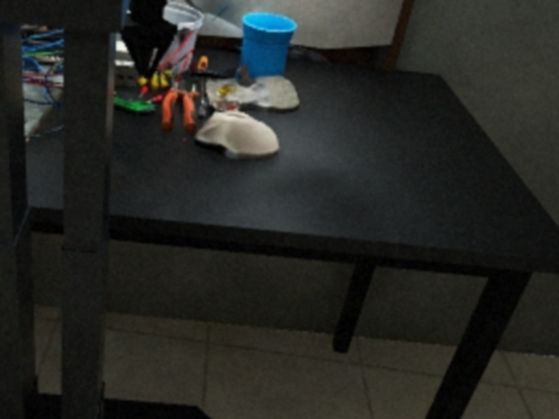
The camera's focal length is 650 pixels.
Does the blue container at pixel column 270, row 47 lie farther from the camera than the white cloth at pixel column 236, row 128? Yes.
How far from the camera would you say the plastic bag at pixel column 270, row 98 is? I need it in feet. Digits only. 4.0
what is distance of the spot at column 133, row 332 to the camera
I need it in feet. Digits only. 5.9
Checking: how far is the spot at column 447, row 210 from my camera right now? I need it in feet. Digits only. 3.4
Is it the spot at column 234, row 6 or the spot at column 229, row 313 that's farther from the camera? spot at column 229, row 313
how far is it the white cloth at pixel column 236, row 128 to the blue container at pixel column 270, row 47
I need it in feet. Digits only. 0.8
